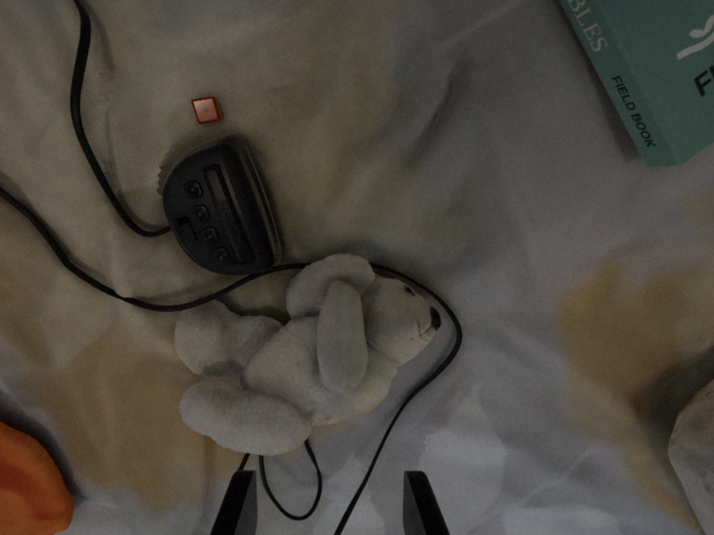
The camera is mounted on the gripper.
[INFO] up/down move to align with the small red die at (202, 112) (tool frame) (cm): 16.3 up
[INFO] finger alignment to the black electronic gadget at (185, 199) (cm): 9.3 to the left, 10.5 up
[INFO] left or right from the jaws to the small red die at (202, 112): left
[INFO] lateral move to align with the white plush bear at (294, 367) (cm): 2.5 to the left
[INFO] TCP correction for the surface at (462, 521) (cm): 14.8 to the right, 24.5 down
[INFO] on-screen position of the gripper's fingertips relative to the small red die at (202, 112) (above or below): below
